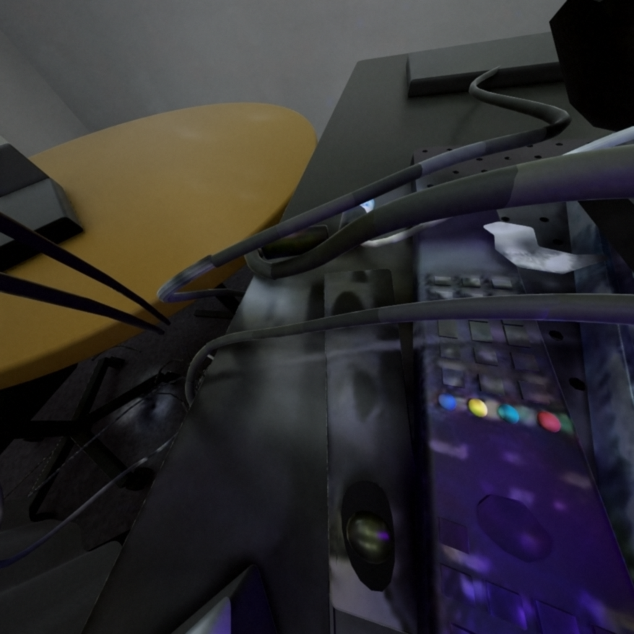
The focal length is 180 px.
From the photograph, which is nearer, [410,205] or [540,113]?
[410,205]

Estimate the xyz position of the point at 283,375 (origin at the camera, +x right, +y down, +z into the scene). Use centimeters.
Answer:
(-2.1, 3.8, 11.8)

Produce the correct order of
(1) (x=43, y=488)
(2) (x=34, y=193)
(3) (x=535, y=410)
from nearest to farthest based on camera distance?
(3) (x=535, y=410) < (2) (x=34, y=193) < (1) (x=43, y=488)

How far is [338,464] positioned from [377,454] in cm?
1.8

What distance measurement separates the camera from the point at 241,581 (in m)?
0.070

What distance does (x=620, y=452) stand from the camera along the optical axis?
0.067m

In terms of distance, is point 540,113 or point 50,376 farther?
point 50,376

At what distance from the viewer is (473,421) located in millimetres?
68

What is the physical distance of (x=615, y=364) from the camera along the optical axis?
0.077 meters

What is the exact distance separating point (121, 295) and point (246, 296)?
0.170 metres

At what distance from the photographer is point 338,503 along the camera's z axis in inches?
3.00

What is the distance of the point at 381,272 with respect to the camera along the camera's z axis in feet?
0.437

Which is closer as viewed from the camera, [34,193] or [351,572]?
[351,572]

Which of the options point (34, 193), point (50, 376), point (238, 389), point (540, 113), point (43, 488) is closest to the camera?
point (238, 389)

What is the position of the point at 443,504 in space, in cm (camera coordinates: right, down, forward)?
(4.1, 6.0, 5.9)

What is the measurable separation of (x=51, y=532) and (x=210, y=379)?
37.8 cm

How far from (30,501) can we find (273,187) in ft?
4.192

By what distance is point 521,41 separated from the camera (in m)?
0.375

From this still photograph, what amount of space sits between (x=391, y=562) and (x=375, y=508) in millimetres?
14

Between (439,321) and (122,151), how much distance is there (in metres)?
0.795

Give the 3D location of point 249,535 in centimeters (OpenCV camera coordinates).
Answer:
(-3.1, 10.0, 8.4)

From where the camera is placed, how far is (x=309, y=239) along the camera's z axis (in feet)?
0.407

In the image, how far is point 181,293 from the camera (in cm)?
13.9
